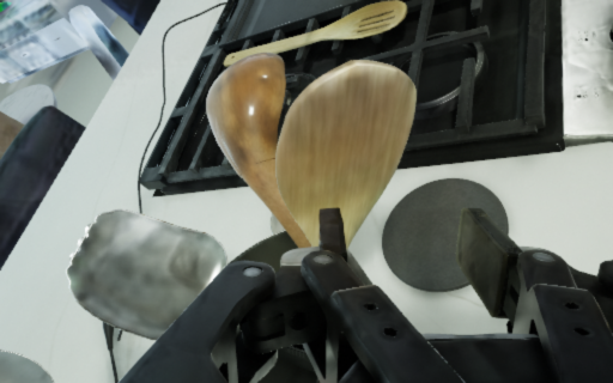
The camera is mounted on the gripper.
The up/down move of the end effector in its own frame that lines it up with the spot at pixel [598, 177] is 5 centimeters down.
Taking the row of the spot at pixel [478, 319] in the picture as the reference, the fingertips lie above it.
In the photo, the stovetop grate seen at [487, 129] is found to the right of the gripper.
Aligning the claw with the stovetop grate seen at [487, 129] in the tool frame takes 14 centimeters to the right and 2 centimeters down.
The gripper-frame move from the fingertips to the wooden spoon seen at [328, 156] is 2 centimeters to the left, 2 centimeters up and 3 centimeters forward.
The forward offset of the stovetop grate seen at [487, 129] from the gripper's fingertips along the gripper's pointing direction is 27 centimeters.
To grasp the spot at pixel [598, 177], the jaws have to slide right.
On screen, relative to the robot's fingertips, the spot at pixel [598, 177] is higher.
